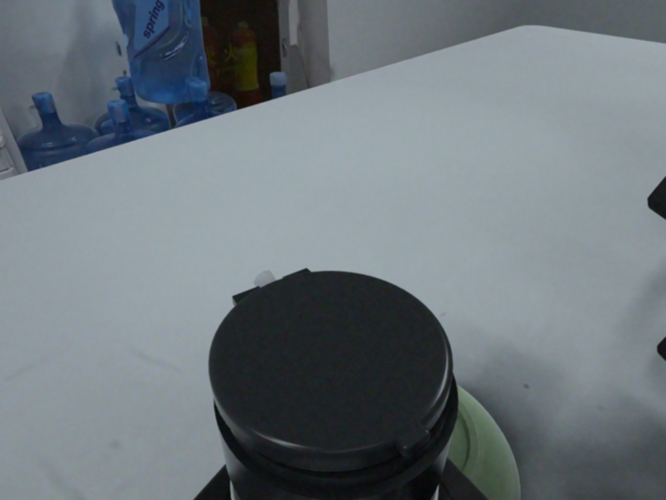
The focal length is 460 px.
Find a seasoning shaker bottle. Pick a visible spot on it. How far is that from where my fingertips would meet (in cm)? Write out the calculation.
Where the fingertips would meet: at (333, 468), depth ≈ 10.6 cm
Seasoning shaker bottle: at (309, 349), depth ≈ 6.8 cm
Forward = object depth - fingertip depth = 6.8 - 10.6 = -3.8 cm
Right of the fingertips ≈ -0.4 cm
Down from the fingertips ≈ -3.5 cm
Straight-line distance = √(forward² + right² + down²) = √((-3.8)² + (-0.4)² + (-3.5)²) = 5.2 cm
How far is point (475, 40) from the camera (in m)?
0.857
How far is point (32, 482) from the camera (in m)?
0.192
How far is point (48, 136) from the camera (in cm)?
153.3
